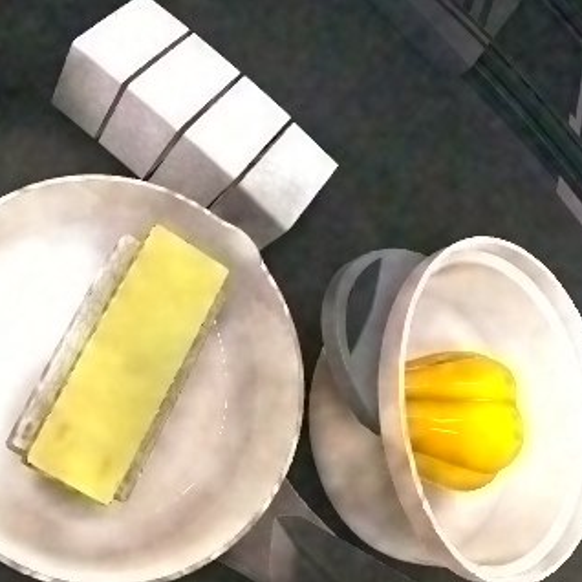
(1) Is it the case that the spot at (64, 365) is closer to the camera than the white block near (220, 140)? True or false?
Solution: true
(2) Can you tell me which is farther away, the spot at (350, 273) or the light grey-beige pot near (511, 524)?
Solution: The light grey-beige pot near (511, 524), by depth.
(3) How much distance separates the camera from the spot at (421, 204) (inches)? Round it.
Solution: It's 11 inches away.
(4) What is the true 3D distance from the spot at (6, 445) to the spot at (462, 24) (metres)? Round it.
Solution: Close to 0.32 metres.
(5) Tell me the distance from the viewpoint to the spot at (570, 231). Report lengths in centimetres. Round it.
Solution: Roughly 36 centimetres.
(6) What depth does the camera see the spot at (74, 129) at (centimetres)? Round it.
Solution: Roughly 21 centimetres from the viewpoint.
